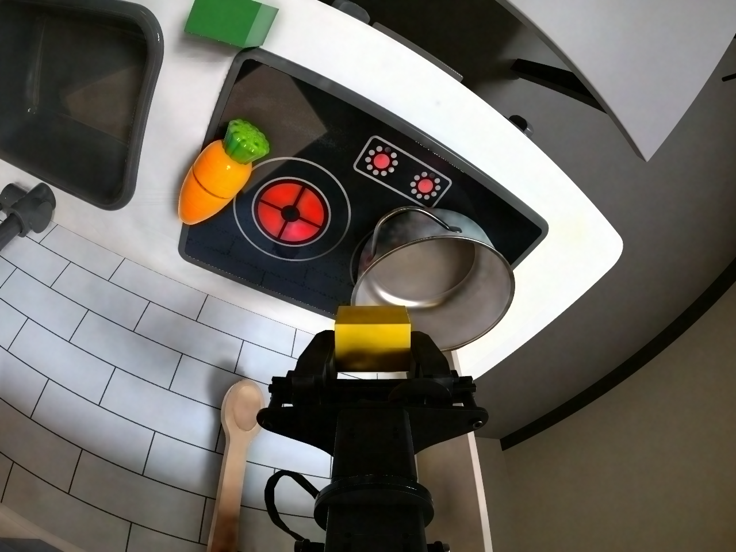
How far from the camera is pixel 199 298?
288mm

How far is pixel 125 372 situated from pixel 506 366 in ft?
4.996

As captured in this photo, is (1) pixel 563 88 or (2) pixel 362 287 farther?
(1) pixel 563 88

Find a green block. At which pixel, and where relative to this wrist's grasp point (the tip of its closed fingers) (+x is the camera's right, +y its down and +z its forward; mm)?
[221, 24], offset (-78, -171, -68)

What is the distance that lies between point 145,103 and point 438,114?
0.674ft

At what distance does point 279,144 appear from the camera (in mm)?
201

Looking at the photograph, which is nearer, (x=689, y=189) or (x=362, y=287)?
(x=362, y=287)

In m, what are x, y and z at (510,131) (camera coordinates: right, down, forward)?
(0.100, -0.101, 0.198)

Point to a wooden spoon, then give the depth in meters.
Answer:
[232,413], 0.210 meters

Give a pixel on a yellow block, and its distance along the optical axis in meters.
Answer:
[367,333], 0.164 meters

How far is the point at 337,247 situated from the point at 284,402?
14.2 cm

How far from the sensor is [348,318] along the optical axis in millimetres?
171

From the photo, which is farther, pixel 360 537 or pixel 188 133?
pixel 188 133

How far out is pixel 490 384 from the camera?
4.978ft

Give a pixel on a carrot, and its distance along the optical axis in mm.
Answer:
[236,154], 173 mm

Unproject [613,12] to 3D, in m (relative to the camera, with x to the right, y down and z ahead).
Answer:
(0.265, -0.285, 0.194)

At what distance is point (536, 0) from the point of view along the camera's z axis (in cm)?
20.5

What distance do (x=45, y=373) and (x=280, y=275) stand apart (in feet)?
0.737

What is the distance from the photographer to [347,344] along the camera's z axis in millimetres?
164

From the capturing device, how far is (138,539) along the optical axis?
0.410ft

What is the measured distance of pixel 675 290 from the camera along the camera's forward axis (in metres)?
1.115

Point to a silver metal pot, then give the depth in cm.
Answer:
(443, 297), 29.5 cm
